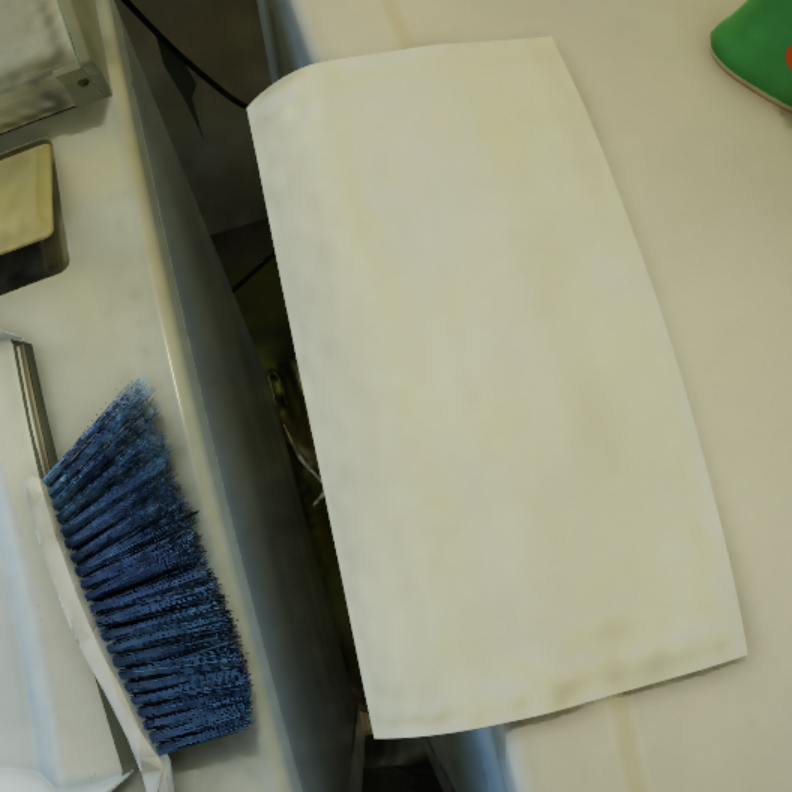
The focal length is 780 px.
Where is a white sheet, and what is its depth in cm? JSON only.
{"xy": [575, 426], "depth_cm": 28.0}
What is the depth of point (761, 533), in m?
0.272
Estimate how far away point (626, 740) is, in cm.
26.4
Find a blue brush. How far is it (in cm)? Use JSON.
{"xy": [71, 533], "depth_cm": 34.4}
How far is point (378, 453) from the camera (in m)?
0.287
